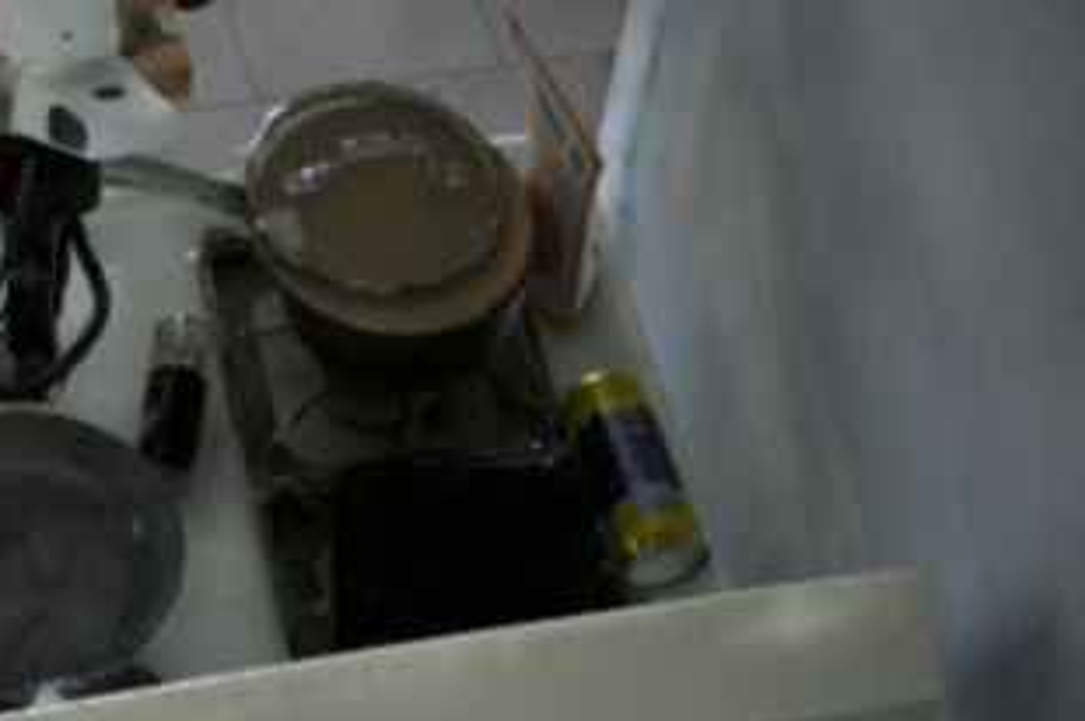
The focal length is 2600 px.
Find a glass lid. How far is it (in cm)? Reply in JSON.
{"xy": [316, 173], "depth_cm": 165.8}
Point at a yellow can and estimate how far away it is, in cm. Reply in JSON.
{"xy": [649, 523], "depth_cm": 163.0}
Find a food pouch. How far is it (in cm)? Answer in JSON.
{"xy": [565, 169], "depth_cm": 168.8}
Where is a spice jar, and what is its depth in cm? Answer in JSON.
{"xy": [183, 386], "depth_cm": 170.9}
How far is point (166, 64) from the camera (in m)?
2.185
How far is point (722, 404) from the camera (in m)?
1.830
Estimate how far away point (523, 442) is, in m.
1.754
